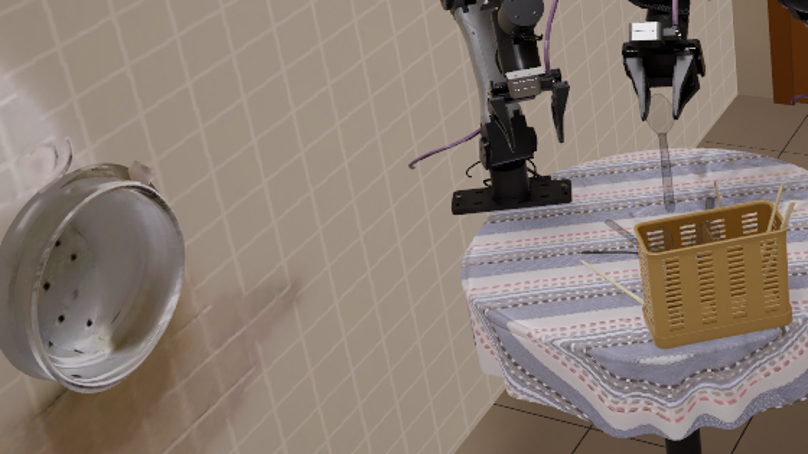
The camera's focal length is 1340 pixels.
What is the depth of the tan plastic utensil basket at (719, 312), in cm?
181.4
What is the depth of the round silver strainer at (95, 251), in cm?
179.1
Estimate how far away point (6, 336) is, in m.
1.690
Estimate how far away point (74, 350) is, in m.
1.792
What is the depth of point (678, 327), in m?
1.856
